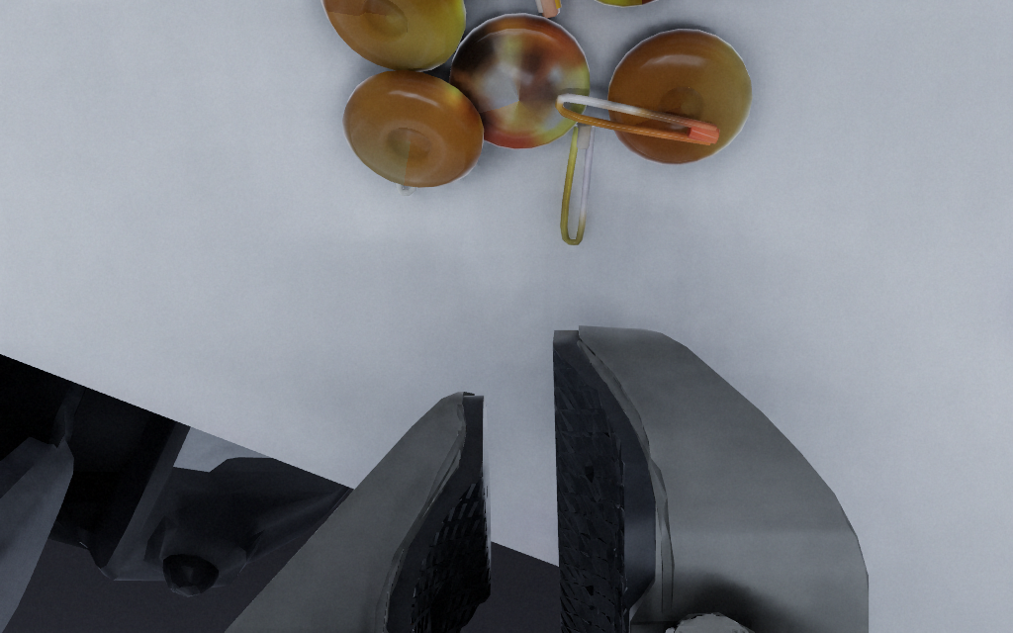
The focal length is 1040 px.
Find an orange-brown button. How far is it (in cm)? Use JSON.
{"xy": [440, 146], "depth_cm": 14.2}
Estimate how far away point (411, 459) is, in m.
0.112
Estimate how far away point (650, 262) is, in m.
0.167
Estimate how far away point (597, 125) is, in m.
0.141
